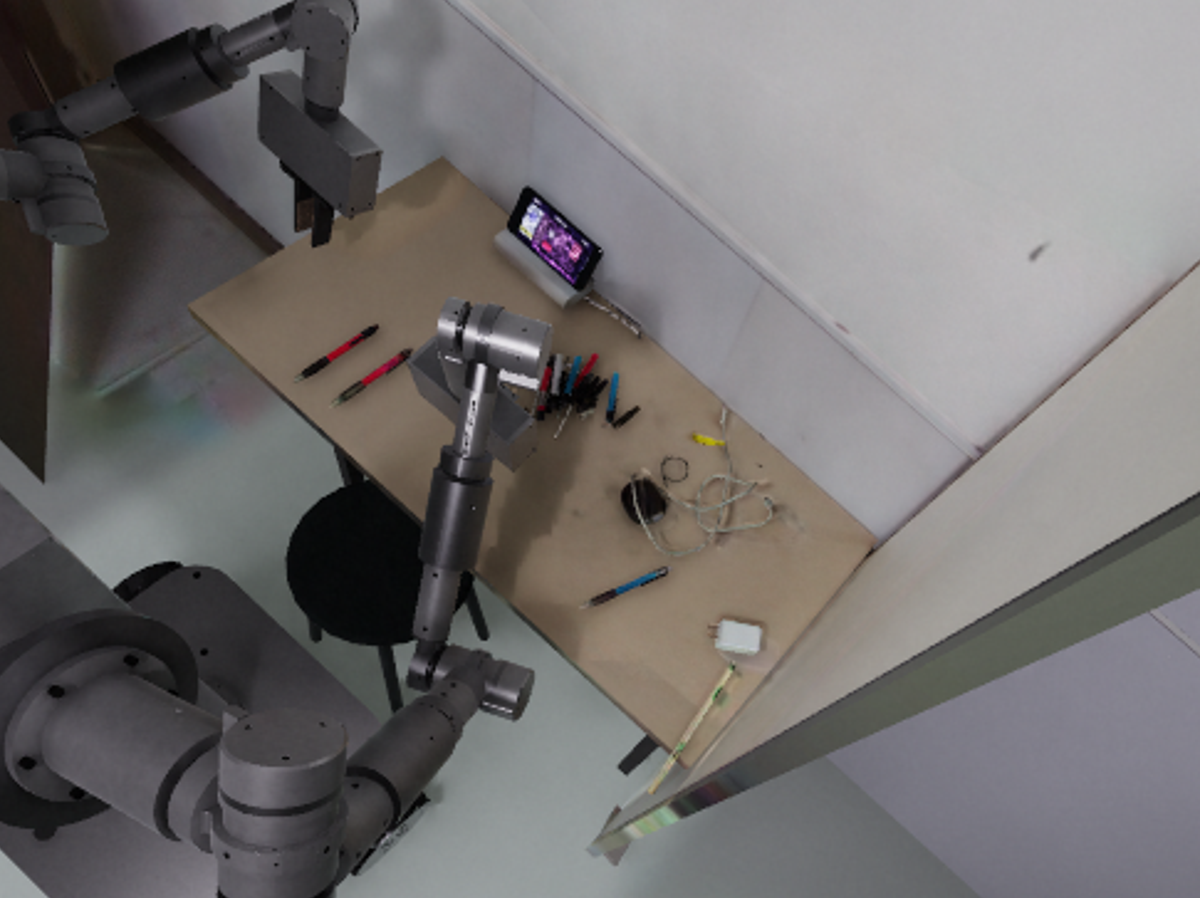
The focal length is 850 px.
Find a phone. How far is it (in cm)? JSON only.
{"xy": [533, 209], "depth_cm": 124.3}
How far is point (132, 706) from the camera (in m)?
0.592
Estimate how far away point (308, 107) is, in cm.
96.1
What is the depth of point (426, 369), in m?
0.931
